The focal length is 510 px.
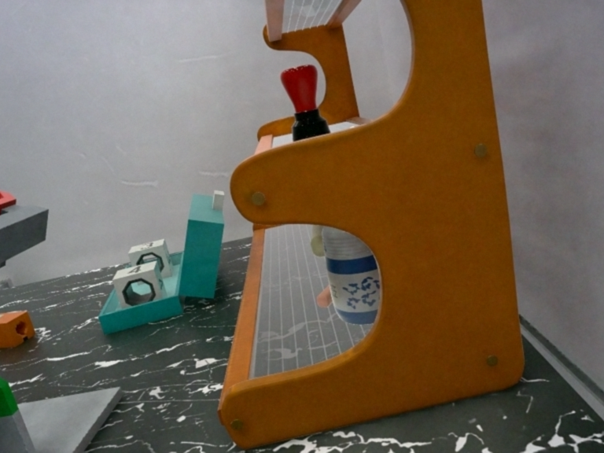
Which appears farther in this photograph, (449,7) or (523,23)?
(523,23)

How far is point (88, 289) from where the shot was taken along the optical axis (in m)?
0.75

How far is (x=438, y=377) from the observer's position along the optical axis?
0.31m

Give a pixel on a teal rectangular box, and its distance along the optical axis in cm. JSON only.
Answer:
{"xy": [197, 269], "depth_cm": 56.5}

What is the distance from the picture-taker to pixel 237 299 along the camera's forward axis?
57.9 cm

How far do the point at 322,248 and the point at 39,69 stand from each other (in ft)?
2.01

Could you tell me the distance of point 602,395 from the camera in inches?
13.05

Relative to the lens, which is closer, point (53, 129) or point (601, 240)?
point (601, 240)

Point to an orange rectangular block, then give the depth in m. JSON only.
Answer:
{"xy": [14, 326], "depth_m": 0.588}

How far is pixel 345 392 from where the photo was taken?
12.23 inches

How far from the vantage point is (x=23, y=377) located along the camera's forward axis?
50.0cm

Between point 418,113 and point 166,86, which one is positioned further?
point 166,86

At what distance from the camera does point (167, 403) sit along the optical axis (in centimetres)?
39.5

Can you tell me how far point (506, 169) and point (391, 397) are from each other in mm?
210

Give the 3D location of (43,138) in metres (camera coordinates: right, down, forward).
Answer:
(-0.439, -0.149, 0.885)

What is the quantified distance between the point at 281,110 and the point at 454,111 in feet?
2.03

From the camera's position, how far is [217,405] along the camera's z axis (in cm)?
37.6

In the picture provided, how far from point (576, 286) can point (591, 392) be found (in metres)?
0.07

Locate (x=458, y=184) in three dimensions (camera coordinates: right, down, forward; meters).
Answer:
(0.088, -0.024, 0.283)
